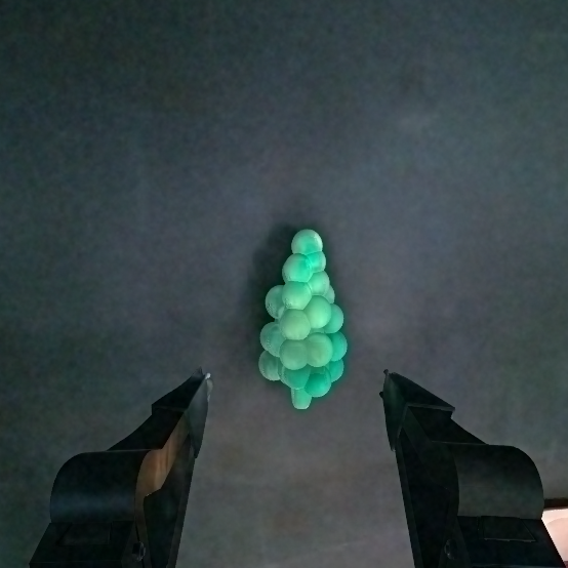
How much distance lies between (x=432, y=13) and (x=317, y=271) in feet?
0.397

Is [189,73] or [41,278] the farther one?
[41,278]

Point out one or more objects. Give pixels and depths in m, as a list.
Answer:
- green grapes (291, 354): 0.217 m

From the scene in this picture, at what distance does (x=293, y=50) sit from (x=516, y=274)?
155 mm

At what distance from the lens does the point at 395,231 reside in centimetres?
24.4

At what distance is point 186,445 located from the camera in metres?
0.167

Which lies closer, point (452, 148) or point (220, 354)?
point (452, 148)

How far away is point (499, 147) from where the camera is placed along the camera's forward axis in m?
0.234

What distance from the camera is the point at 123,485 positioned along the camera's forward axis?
4.52 inches

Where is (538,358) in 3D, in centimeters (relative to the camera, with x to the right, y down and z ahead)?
(14.0, 4.1, 27.1)

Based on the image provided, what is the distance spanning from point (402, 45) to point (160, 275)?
152 millimetres

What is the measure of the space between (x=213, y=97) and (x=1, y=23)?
8.9cm

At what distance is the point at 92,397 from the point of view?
0.263m

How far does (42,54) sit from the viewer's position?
0.696 ft

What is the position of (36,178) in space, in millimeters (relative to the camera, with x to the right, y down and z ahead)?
(-112, -47, 228)

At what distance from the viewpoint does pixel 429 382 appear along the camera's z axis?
0.893 ft

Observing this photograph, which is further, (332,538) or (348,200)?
(332,538)

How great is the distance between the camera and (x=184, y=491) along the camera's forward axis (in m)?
0.158
